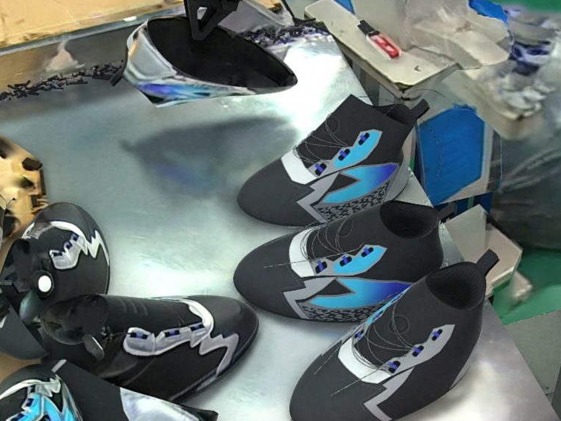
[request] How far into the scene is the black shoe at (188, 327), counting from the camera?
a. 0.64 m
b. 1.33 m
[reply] b.
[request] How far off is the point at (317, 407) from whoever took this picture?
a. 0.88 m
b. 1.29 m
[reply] b.
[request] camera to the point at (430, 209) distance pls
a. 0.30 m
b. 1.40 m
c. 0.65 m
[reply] b.
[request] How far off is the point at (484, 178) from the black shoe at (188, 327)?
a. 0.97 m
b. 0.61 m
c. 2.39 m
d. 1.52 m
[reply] a.
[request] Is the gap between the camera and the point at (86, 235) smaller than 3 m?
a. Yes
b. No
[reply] a.
